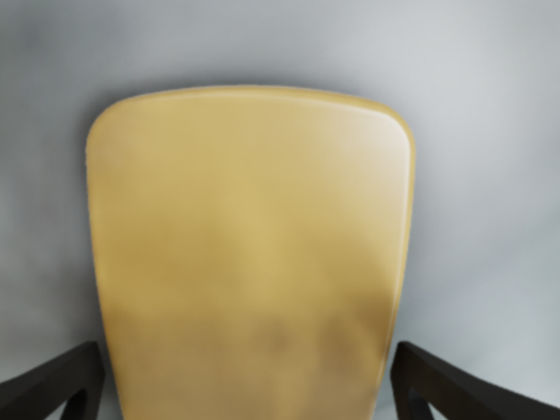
Has the surface at (534, 270) got more than 3.1 in of space between it and the camera?
=> yes
How much extra depth does the surface at (492, 351) have over the surface at (153, 160)? (Unit: inches)
=> around 2.0 in
Has the surface at (532, 207) got more than 8.5 in of space between it and the camera?
=> no
Distance from the surface at (503, 373) to the surface at (292, 147)? (Unit: inches)
=> around 5.1 in
